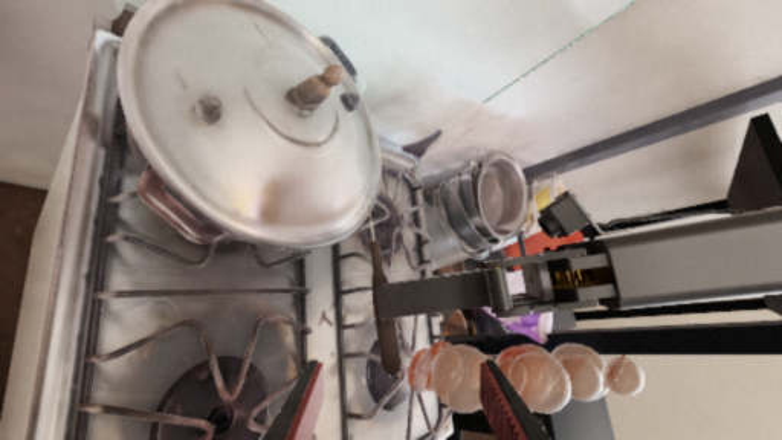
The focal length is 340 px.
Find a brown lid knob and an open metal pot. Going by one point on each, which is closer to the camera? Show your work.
Brown lid knob: at (300, 95), depth: about 27.9 cm
Open metal pot: at (510, 196), depth: about 100.7 cm
Depths: 27.9 < 100.7
Closer to the camera: brown lid knob
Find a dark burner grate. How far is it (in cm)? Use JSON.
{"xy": [96, 310], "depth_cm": 28.5}
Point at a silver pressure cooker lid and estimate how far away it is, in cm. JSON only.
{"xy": [289, 187], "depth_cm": 28.5}
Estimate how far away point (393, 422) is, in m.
0.50
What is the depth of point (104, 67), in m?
0.33
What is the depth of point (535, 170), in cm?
99.3
